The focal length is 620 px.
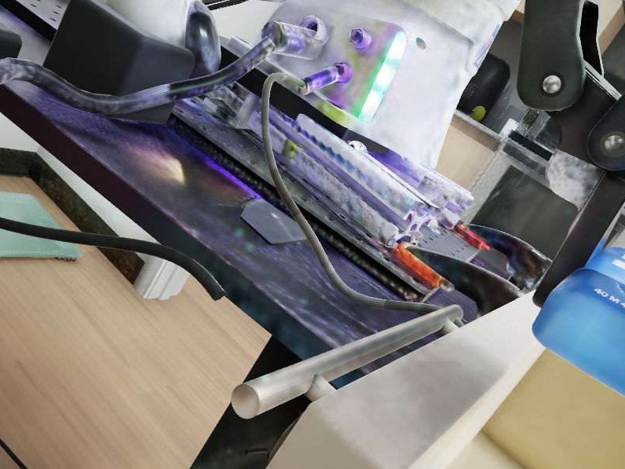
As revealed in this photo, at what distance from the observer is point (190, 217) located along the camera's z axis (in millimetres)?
342

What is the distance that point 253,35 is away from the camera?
1.518 m

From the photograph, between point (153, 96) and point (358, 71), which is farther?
point (358, 71)

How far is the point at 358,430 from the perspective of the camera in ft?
0.350

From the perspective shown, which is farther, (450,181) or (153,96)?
(450,181)

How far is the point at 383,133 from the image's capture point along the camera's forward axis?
1.677 ft

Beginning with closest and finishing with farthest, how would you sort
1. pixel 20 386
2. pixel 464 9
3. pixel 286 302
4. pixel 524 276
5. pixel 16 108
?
pixel 286 302
pixel 16 108
pixel 464 9
pixel 524 276
pixel 20 386

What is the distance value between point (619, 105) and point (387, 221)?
31.2 cm

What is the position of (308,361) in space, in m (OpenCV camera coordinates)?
(-0.001, 0.041, 0.202)

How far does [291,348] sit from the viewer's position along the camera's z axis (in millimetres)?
307

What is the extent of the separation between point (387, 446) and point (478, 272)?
33.7 centimetres

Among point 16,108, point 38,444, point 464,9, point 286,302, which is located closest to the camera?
point 286,302

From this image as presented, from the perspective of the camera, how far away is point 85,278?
162.5cm

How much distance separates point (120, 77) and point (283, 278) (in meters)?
0.181

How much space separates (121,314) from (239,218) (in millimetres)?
1284

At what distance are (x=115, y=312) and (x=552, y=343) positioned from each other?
1.539 meters

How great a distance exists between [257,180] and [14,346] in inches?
40.78

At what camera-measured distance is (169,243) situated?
32.8 cm

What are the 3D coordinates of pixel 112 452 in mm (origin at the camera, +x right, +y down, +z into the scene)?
(-377, 411, 1165)

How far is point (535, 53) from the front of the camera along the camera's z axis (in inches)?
5.61

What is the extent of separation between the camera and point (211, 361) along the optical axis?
5.263 ft

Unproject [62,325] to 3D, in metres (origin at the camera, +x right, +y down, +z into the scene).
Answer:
(-0.572, 0.208, 1.406)

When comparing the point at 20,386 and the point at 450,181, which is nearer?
the point at 450,181
